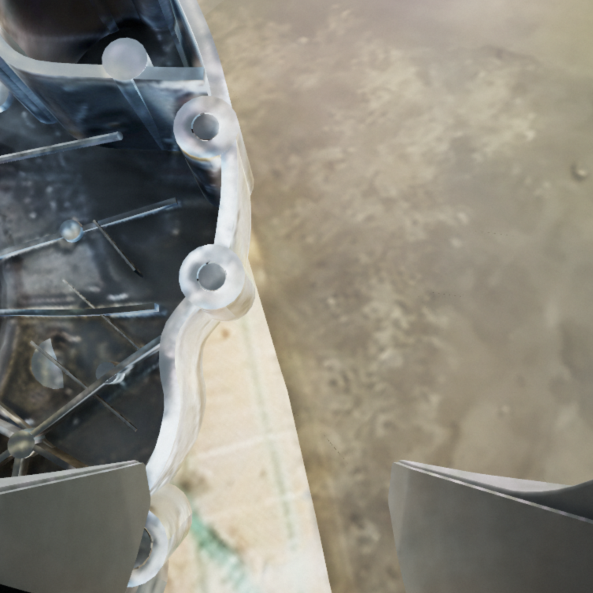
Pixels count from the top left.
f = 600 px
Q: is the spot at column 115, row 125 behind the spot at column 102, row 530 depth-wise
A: Yep
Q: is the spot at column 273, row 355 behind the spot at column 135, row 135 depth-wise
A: Yep
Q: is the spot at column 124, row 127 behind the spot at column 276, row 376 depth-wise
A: Nope
